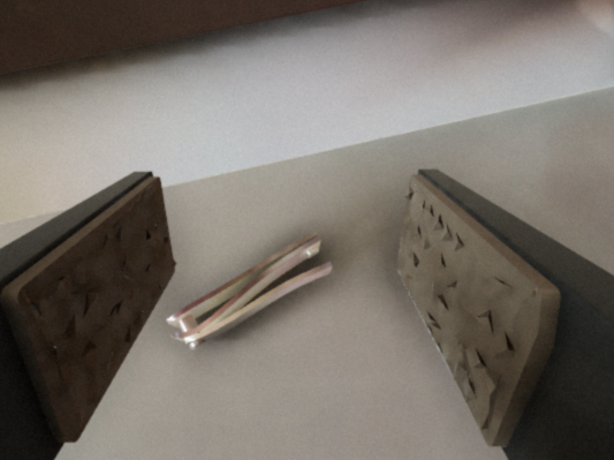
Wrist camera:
[INFO] the spot at pixel (x=570, y=238) lateral side relative to the gripper: right
[INFO] the spot at pixel (x=550, y=197) lateral position vs fingertips: 3.2 inches right
[INFO] jaw tip to the small silver nail clipper distance: 0.6 inches
[INFO] remaining gripper advance to the spot at pixel (x=570, y=238): 0.7 inches
[INFO] Up or down in image to aim the jaws at the spot at pixel (x=570, y=238): down
